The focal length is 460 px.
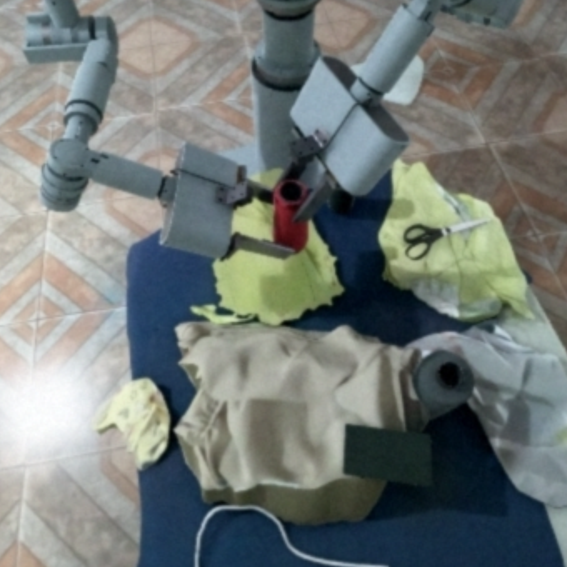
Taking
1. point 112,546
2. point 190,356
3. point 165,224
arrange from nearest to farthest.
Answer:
point 165,224
point 190,356
point 112,546

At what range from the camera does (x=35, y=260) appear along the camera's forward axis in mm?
1701

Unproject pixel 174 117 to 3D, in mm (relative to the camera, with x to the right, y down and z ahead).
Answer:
(-496, -767, 1982)

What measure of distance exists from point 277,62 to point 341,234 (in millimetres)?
362

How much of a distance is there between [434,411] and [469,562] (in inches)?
8.31

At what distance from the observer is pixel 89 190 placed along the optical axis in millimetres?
1825

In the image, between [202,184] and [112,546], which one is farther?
[112,546]

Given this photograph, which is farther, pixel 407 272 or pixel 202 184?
pixel 407 272

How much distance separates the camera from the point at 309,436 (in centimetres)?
68.5

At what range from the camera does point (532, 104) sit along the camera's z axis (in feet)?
6.572

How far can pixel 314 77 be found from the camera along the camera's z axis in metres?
0.523

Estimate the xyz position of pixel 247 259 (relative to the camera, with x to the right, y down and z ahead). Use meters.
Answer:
(-0.068, -0.054, 0.846)

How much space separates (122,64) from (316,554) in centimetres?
221.4

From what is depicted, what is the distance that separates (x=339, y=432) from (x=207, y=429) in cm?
18.7

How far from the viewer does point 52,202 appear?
1.908ft

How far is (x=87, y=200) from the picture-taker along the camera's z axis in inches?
71.09

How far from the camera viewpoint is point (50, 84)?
207.0cm
